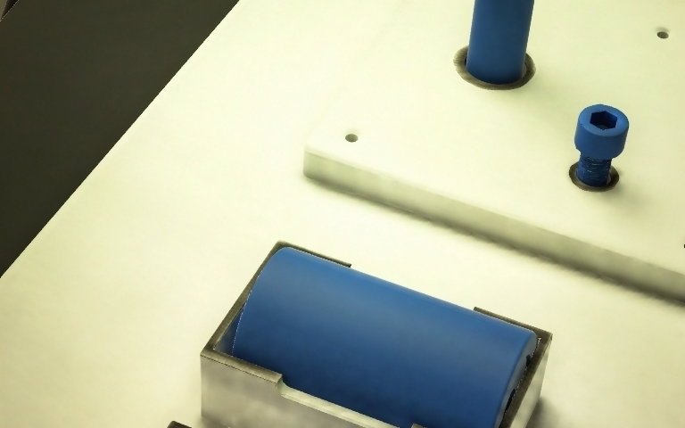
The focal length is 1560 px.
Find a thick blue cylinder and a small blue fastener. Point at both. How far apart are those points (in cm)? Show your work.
Thick blue cylinder: pixel (334, 355), depth ~ 32.2 cm
Small blue fastener: pixel (592, 130), depth ~ 38.0 cm
Offset in the image plane ~ 8.0 cm
Depth offset = 38.0 - 32.2 = 5.8 cm
Straight-line distance = sqrt(offset in the image plane**2 + depth offset**2) = sqrt(8.0**2 + 5.8**2) = 9.9 cm
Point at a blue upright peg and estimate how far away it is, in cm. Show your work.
Pixel: (492, 55)
Edges: (470, 36), (527, 44)
Size in the image = sqrt((527 - 470)**2 + (44 - 36)**2) = 58 px
Physical size ~ 1.5 cm
Depth = focal length * physical size / size in the image = 1560 * 1.5 / 58 = 40.3 cm
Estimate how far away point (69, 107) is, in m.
0.429
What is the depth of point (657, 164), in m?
0.400
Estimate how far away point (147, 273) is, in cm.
37.4
